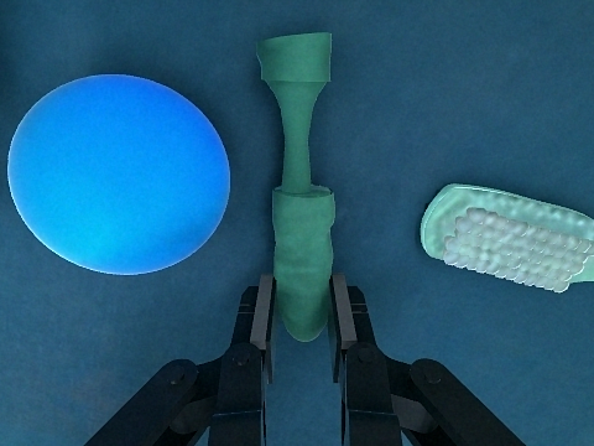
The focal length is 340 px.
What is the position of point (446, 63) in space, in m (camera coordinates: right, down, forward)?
(0.054, -0.057, 0.122)

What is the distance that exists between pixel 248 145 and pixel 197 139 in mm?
41

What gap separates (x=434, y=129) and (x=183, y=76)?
9.7 centimetres

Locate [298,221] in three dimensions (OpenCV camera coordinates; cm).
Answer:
(0.1, -0.1, 11.8)

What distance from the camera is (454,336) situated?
0.572 feet

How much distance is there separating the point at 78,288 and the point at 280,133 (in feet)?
0.409

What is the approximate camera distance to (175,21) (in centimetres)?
11.8

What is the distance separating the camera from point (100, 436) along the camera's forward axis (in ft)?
0.274

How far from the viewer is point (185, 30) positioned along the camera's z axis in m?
0.119

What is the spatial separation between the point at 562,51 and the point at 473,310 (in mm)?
115

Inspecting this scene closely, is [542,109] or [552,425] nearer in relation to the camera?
[542,109]

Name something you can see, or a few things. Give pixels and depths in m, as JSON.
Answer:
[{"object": "light green brush", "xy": [543, 243], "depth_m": 0.133}, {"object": "blue ball", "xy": [147, 171], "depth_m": 0.085}]

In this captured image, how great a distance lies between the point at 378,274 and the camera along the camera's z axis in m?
0.159

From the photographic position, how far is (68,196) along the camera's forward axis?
0.081m

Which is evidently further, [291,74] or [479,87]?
[479,87]

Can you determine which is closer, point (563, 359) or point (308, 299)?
point (308, 299)

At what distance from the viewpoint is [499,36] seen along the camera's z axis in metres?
0.118

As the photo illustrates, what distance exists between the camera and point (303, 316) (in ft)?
0.439
